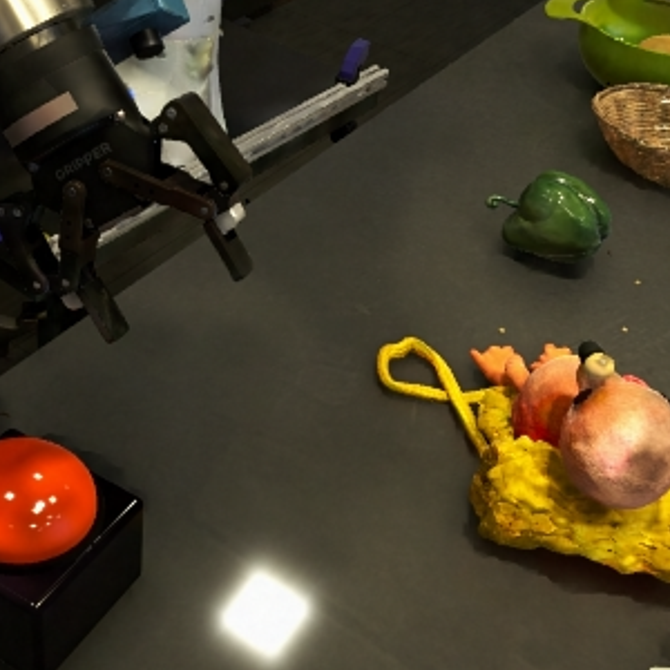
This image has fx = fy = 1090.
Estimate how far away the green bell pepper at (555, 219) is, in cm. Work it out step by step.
Real size ≈ 9.6 cm
Edges: (505, 243), (602, 198)
Size in pixels = √((602 − 505)² + (243 − 198)²) = 107 px
Distance = focal length × real size ÷ size in pixels = 1090 × 9.6 ÷ 107 = 97.8 cm
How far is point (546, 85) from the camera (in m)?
1.34
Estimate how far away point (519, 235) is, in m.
1.01
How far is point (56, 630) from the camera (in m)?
0.62
